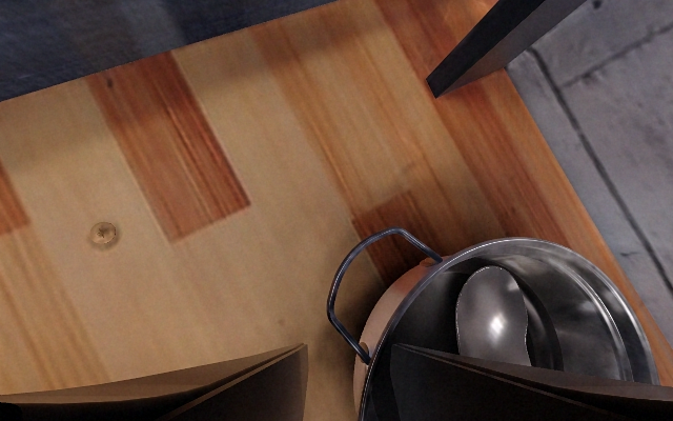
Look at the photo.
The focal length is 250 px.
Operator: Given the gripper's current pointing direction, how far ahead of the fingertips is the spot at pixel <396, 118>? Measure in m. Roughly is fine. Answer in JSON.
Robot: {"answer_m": 0.05}
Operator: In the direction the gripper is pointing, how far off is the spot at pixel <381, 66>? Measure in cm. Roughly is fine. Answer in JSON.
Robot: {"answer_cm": 6}
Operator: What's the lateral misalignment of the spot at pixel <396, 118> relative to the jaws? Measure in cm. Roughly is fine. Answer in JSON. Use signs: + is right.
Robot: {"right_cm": 2}
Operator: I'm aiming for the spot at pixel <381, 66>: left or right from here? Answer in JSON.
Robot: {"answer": "right"}
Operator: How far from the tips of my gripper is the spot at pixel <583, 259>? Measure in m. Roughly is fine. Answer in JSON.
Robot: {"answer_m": 0.08}
